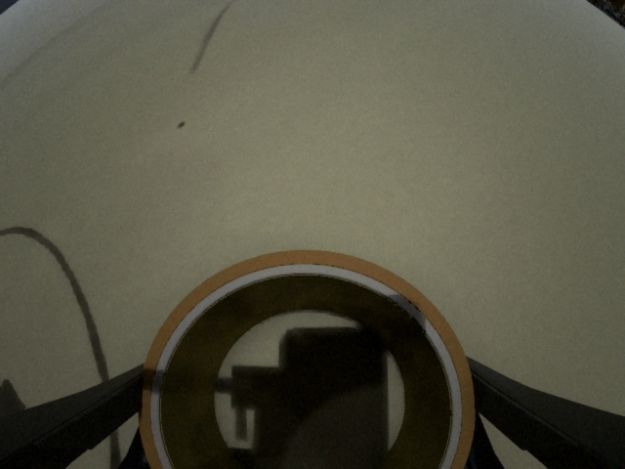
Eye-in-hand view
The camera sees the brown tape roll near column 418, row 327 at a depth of 8 cm.
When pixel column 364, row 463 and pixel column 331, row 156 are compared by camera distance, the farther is pixel column 331, row 156.
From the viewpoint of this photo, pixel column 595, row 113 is 18 cm away.
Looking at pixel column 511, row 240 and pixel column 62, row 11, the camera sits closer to pixel column 511, row 240.
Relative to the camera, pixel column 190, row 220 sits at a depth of 15 cm.
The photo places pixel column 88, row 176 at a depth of 16 cm.
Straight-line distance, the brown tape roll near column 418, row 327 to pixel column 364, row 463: 7 cm.
